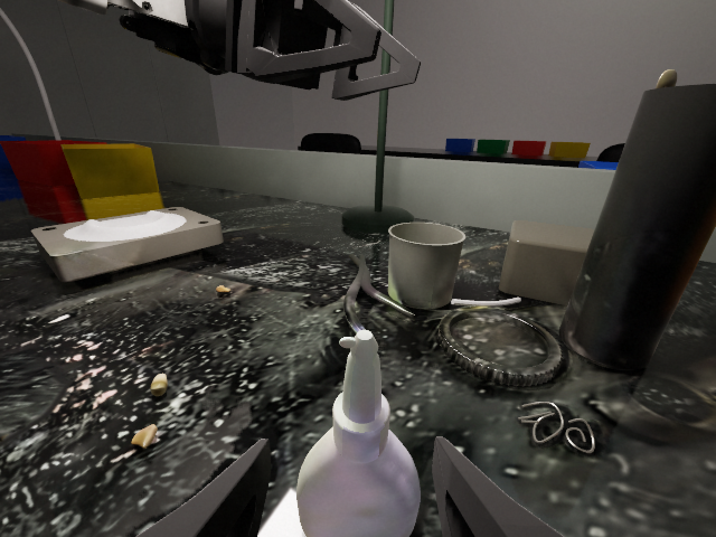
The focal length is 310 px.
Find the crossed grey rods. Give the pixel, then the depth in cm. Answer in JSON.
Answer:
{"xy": [349, 309], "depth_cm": 22.4}

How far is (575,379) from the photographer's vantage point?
181mm

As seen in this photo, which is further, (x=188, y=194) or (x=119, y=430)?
(x=188, y=194)

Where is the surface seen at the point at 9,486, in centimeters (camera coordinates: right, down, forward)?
(-13.6, 8.5, 12.1)

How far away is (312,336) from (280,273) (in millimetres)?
110

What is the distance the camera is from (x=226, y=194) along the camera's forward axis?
65.9cm

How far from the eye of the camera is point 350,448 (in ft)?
0.26

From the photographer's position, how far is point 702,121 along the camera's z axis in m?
0.14

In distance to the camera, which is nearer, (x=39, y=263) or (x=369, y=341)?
(x=369, y=341)

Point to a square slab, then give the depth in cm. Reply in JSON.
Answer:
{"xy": [188, 233], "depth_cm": 31.2}

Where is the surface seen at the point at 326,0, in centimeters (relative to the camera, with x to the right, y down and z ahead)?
(-1.7, -14.6, 17.0)

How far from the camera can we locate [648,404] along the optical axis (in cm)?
16.5

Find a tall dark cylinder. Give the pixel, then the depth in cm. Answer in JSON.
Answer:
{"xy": [679, 121], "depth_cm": 14.1}

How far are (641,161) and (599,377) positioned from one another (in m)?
0.12

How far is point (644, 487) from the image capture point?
12.6cm

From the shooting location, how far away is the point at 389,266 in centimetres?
25.4

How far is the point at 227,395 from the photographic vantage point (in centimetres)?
16.5

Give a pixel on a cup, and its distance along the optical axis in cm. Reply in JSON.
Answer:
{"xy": [430, 276], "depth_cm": 23.2}

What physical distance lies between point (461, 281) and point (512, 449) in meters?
0.17

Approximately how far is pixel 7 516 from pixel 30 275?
0.861ft

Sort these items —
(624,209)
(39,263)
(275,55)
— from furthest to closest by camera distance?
(39,263) > (275,55) > (624,209)
